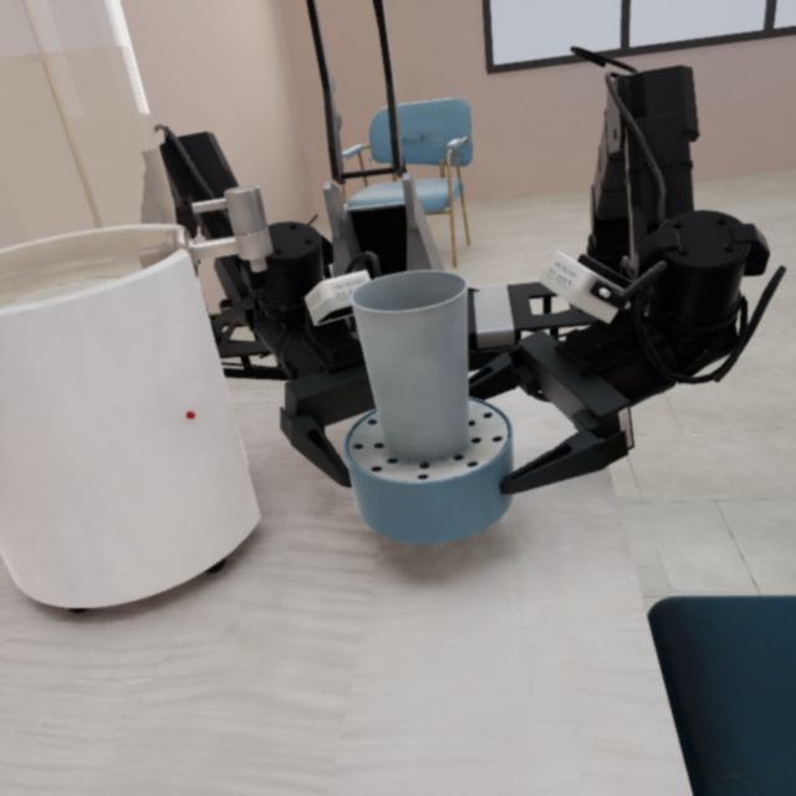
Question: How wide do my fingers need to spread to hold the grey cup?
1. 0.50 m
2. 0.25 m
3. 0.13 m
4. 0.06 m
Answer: 4

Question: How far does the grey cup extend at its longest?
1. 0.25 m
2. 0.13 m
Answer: 2

